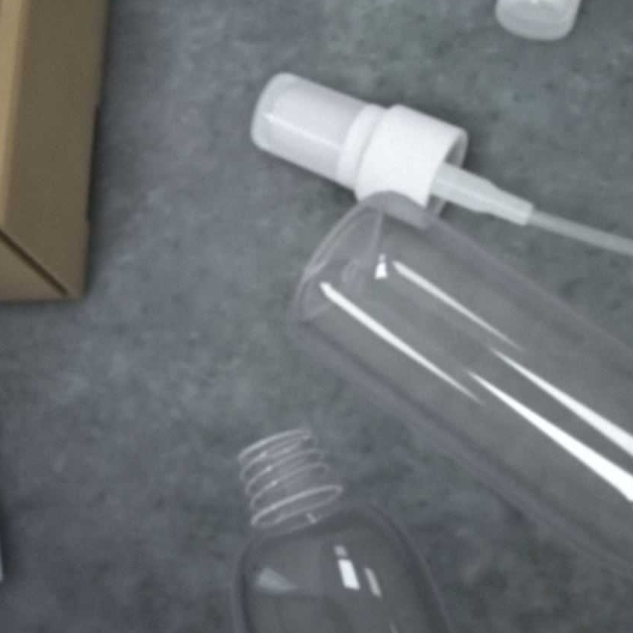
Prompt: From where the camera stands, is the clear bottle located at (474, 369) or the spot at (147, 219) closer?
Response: clear bottle located at (474, 369)

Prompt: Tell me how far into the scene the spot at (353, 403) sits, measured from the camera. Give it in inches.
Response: 9.5

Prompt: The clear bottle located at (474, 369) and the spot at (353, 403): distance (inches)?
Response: 1.8

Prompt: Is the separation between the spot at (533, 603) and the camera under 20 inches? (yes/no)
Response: Yes.

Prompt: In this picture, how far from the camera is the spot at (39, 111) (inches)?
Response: 9.2

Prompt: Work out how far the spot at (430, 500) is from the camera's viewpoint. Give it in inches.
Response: 9.2

